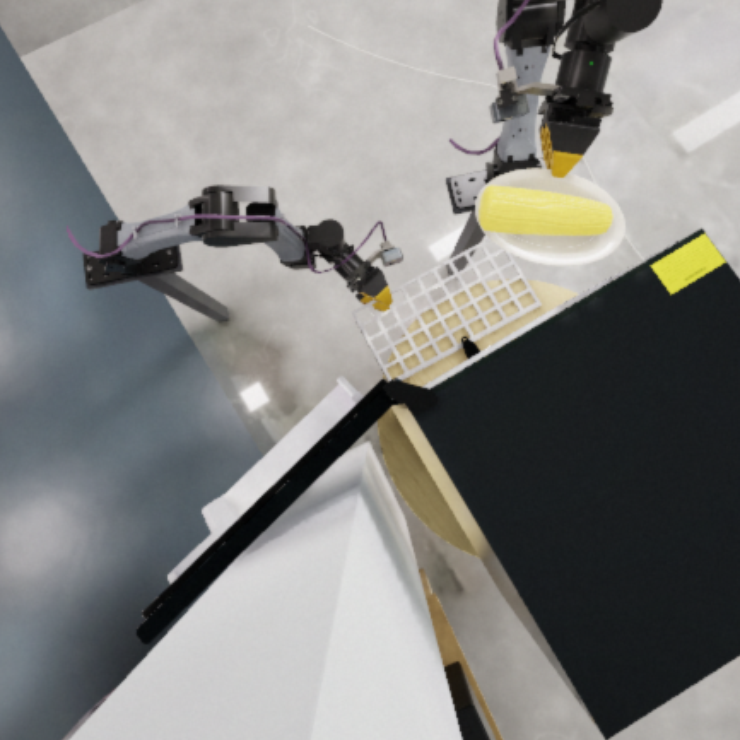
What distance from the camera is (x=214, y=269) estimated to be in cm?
188.6

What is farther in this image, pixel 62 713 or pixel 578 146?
pixel 62 713

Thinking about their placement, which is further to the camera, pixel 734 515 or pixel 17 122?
pixel 17 122

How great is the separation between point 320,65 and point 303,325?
3.169 ft

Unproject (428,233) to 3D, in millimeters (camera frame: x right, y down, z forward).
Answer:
(198, -476, 1886)

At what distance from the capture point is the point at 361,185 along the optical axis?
1899mm

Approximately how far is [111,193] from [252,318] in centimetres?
70.0

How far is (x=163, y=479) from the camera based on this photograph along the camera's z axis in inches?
72.60

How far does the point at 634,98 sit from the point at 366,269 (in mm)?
1419

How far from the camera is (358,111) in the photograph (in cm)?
191.6

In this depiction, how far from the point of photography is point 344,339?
1.867 m

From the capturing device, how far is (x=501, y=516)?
65.1 centimetres

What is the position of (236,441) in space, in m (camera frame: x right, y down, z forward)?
(-0.443, 0.229, 1.849)

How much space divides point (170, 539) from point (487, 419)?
4.900ft

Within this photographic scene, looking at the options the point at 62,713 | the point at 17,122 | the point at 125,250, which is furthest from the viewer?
the point at 17,122

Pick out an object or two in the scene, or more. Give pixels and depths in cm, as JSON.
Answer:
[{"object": "black mini fridge", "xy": [653, 436], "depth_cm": 65.7}, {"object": "yellow corn cob", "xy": [532, 211], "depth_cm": 65.7}]

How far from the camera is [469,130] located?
1.907 metres

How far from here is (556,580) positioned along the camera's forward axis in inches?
25.48
